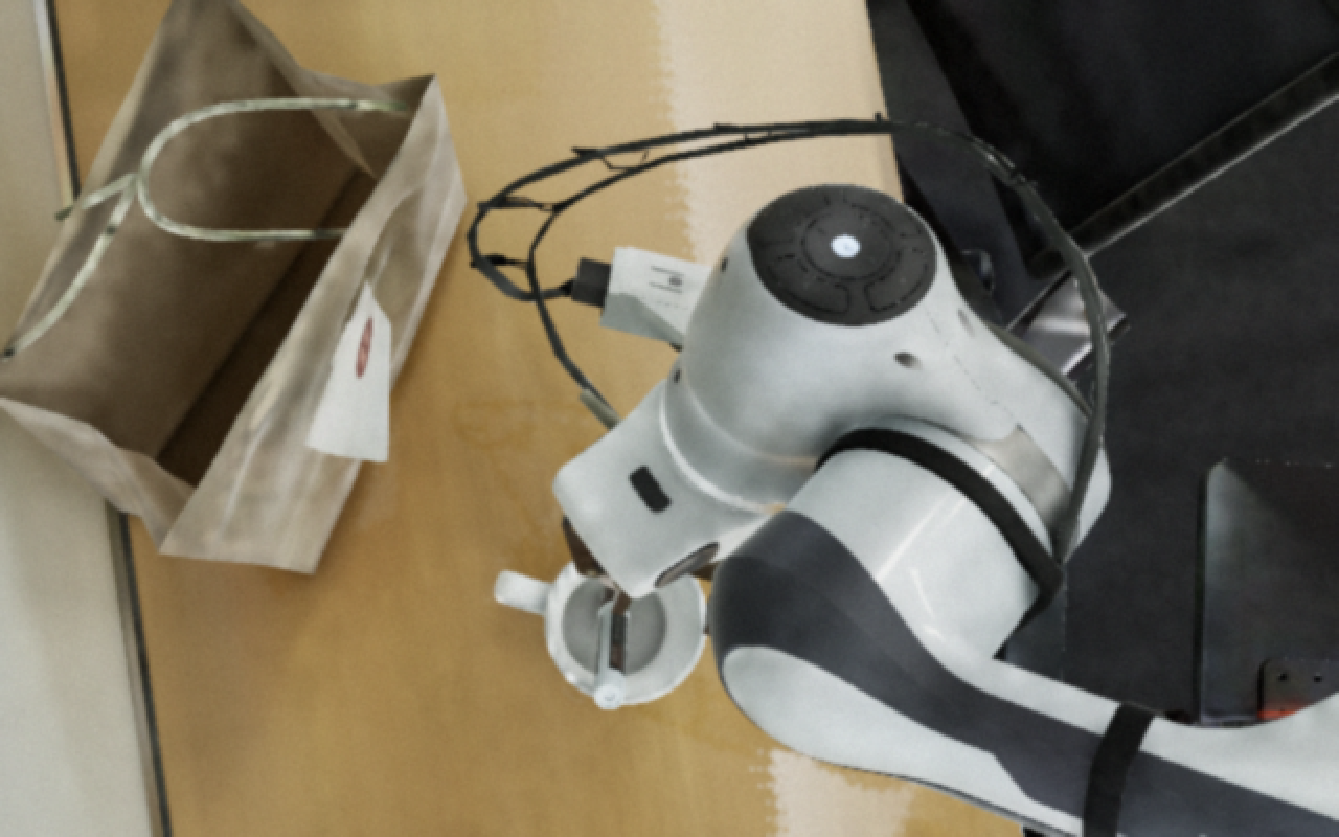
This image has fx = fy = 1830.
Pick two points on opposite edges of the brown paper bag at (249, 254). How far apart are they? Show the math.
True size ≈ 23.6 cm
Edges: (148, 529), (317, 71)
Apparent size = √((317 - 148)² + (529 - 71)²) = 488 px
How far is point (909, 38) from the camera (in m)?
2.085
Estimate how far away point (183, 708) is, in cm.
111.3
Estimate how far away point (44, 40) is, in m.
1.153
